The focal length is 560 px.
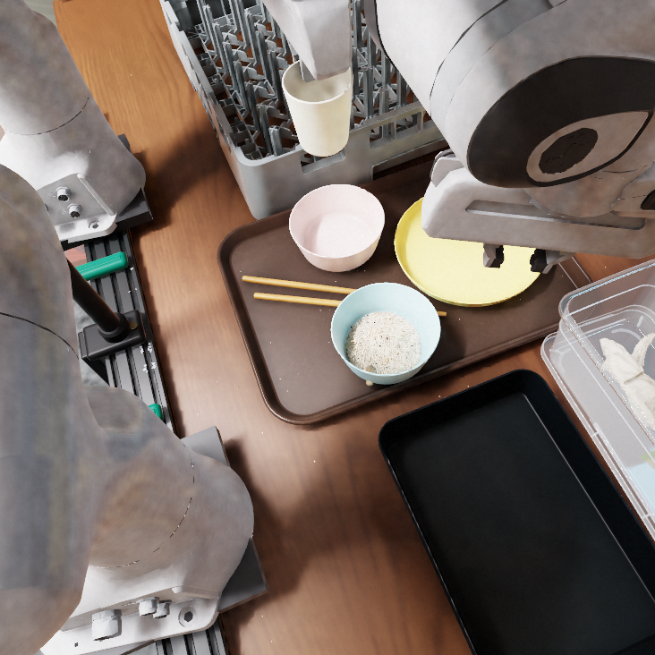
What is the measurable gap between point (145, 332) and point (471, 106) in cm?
49.9

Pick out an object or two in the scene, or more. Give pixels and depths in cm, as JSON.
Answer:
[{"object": "clear plastic container", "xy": [633, 490], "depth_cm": 54.3}, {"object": "black tray", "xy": [562, 534], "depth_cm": 53.5}, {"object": "light blue bowl", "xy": [411, 305], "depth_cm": 65.0}, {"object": "white cup", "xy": [322, 136], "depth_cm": 61.7}, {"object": "clear plastic bin", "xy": [576, 354], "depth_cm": 55.5}]

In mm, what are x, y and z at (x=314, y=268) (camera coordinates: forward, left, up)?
(721, 17, 75)

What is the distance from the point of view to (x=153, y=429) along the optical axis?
355 mm

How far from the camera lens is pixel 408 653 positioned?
49.9 cm

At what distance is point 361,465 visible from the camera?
0.59 metres

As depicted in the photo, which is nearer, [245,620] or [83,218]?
[245,620]

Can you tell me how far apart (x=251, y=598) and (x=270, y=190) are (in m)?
0.48

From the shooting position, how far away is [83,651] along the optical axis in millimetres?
486

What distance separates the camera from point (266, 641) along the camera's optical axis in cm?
51.4

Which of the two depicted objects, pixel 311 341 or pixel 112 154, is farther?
pixel 112 154

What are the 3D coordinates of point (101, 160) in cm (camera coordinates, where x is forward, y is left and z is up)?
(70.6, 28.4, 21.0)

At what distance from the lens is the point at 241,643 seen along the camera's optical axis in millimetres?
515

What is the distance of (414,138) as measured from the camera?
0.76 metres

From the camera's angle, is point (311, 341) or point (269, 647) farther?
point (311, 341)

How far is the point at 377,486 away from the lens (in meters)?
0.58

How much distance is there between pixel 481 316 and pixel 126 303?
43.7 cm

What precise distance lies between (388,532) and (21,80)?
60.0cm
